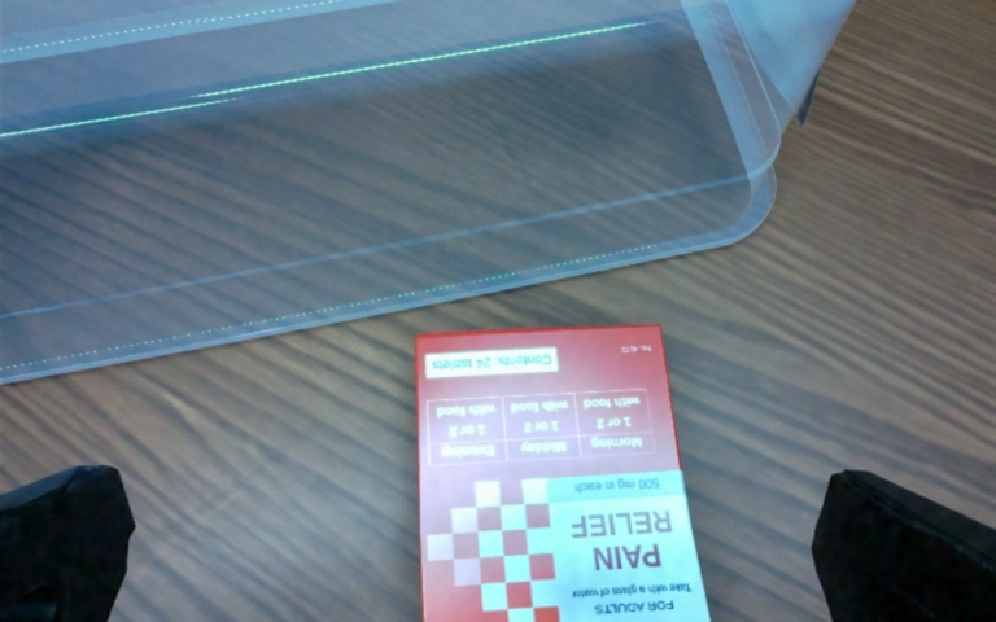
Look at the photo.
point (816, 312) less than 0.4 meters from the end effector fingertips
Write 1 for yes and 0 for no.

1

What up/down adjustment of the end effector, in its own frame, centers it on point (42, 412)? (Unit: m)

down by 0.057 meters

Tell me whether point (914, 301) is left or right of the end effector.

right

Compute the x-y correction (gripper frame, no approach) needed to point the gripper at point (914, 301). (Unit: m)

right by 0.140 meters / down by 0.033 meters

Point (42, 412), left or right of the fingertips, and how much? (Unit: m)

left by 0.137 meters

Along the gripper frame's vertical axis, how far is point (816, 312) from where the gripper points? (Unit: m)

down by 0.036 meters

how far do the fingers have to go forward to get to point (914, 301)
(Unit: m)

approximately 0.138 meters

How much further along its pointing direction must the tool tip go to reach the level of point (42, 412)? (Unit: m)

approximately 0.109 meters

